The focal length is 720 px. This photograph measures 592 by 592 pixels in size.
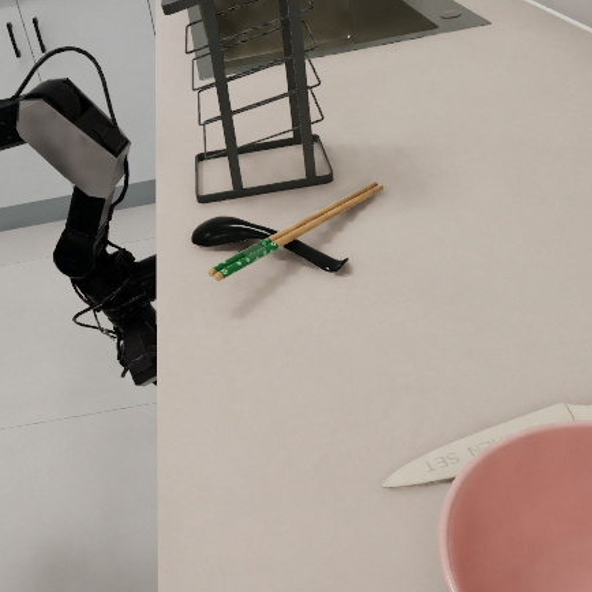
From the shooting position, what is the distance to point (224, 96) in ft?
2.173

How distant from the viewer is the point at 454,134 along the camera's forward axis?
2.589ft

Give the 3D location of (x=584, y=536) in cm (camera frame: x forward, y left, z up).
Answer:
(35.4, -13.0, -11.1)

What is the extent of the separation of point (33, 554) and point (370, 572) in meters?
1.173

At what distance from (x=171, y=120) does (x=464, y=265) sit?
0.499m

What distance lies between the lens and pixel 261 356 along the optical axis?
0.516 meters

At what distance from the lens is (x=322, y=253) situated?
0.608 metres

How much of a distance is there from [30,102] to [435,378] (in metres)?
0.558

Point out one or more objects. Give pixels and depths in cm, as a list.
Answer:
- wooden chopsticks [253,253]: 57.4 cm
- dark grey dish rack [299,75]: 66.2 cm

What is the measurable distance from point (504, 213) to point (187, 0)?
0.330 m

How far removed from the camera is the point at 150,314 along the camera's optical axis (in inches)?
38.67

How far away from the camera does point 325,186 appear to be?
724 mm

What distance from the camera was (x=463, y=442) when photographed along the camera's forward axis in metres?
0.431

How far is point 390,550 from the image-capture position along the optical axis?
0.380 meters

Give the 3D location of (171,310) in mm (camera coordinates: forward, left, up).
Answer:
(574, 104, -11)
